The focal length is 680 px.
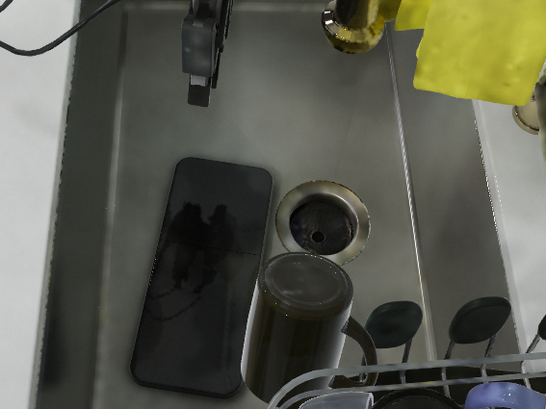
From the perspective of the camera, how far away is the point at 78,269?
691mm

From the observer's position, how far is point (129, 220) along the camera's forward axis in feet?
2.786

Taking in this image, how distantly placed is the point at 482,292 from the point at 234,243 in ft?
1.010

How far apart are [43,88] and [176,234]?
0.260m

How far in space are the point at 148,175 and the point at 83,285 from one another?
0.212m

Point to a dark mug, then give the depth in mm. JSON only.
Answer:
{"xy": [298, 341], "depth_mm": 431}

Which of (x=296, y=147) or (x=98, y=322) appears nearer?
(x=98, y=322)

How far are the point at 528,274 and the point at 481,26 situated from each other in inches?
8.93

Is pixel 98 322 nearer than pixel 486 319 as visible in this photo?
No

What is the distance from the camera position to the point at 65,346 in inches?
24.88

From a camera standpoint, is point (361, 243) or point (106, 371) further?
point (361, 243)

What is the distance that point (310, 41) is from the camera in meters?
0.993

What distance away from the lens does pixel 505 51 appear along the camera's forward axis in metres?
0.516

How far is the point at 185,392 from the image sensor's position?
762 mm

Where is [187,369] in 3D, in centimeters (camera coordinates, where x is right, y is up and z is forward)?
(-9.7, -18.7, 76.4)

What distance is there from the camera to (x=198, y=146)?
90.7 centimetres

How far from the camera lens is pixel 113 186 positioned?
866 mm

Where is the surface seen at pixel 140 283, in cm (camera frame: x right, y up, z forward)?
(-16.1, -9.6, 81.6)
